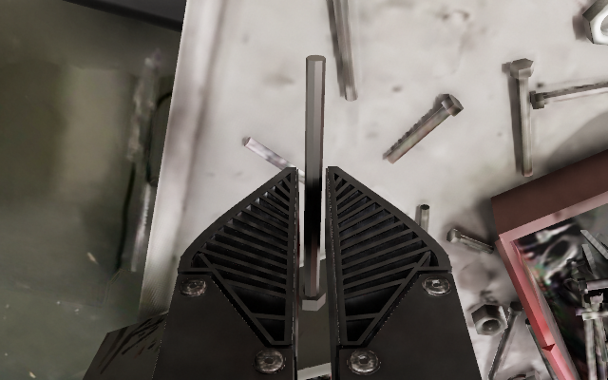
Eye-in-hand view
[request] depth from camera for the small screw at <455, 235>
[reply] 272 millimeters
[request] Along the viewing direction, how far away is the grey nut at <502, 325>?
[reply] 306 millimeters
[request] At what distance from the camera does the spot at pixel <577, 178> appear?
[reply] 245 millimeters
[request] Distance of the spot at pixel <418, 294> from camera < 60 millimeters? (yes/no)
[reply] no
[request] Say the depth of the hex bolt at <404, 147>.
[reply] 244 millimeters
[request] In terms of distance from the camera, does the long grey metal bolt at <317, 72> exceed the spot at pixel <585, 186>? (yes/no)
[reply] no
[request] What is the range offset of the spot at pixel <543, 356> behind the spot at pixel <345, 3>?
[reply] 117 millimeters
[request] am i right that the spot at pixel <362, 339> is further from camera than the spot at pixel <583, 184>
(yes/no)
[reply] no
